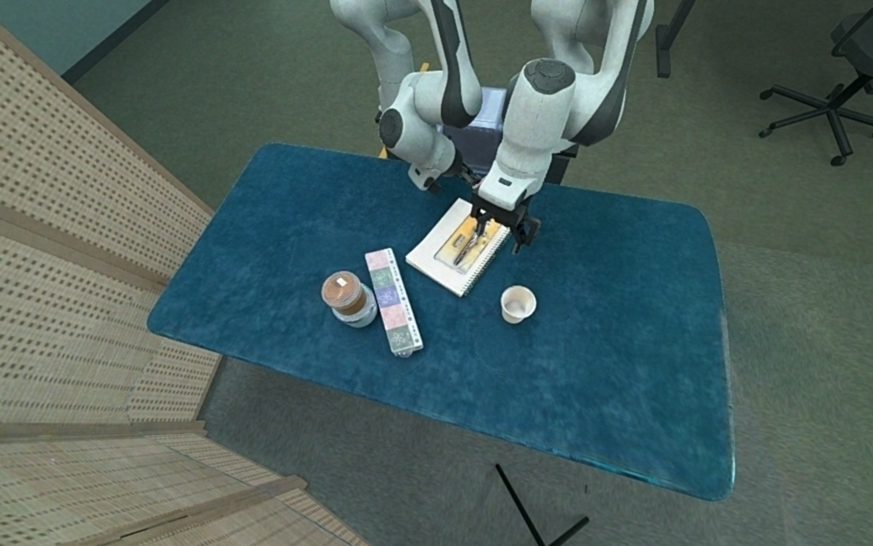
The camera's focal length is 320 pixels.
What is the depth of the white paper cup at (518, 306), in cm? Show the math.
Actual size: about 8.3 cm
Opposite edges: (518, 286), (518, 322)
Apparent size = 322 - 286 = 36 px
Distance = focal length * actual size / apparent size = 320 * 8.3 / 36 = 73.8 cm
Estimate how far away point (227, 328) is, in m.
0.80
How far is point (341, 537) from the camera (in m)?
1.07
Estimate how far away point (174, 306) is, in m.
0.84
